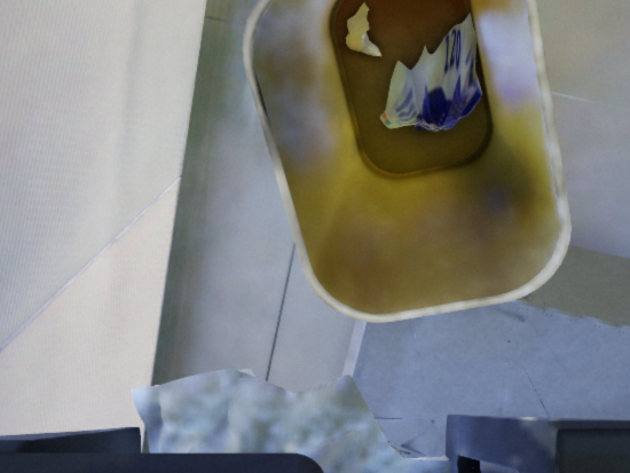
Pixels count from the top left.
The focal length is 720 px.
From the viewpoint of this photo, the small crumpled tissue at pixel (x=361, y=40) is 78 centimeters away.
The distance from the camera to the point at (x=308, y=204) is 60 centimeters.
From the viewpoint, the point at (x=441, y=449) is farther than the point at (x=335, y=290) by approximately 12 centimeters.
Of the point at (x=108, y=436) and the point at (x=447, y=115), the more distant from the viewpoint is the point at (x=447, y=115).
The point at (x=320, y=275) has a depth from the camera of 59 centimeters.
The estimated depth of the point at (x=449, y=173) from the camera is 84 centimeters.
